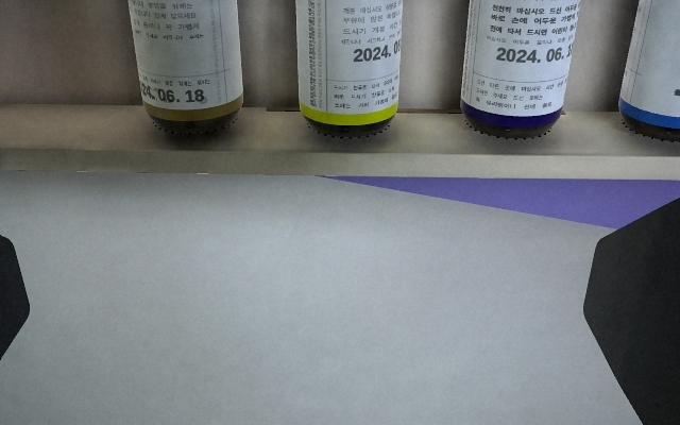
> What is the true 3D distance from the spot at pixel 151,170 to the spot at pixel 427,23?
~7.7 centimeters
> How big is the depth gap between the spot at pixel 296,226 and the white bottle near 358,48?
It's 5.4 centimeters deeper.
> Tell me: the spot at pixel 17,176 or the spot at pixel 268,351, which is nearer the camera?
The spot at pixel 17,176, by the look of it.
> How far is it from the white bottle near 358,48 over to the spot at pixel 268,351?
Just about 11.7 centimeters.
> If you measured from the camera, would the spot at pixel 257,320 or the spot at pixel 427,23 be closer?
It's the spot at pixel 427,23.
